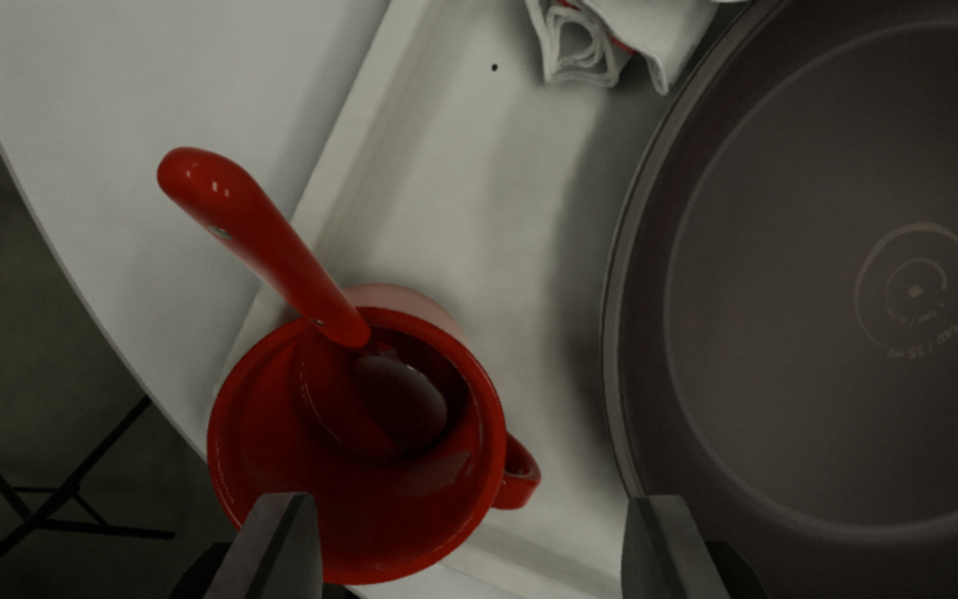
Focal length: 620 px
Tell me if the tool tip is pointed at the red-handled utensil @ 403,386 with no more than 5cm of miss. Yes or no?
no
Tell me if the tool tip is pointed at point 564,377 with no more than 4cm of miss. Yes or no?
no
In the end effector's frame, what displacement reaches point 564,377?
right 3.9cm; down 6.6cm; forward 16.8cm
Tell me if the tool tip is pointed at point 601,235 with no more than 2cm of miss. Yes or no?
no
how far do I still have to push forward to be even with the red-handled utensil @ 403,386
roughly 14.4cm
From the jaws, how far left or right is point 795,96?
right 13.2cm
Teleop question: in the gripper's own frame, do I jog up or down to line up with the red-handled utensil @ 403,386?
down
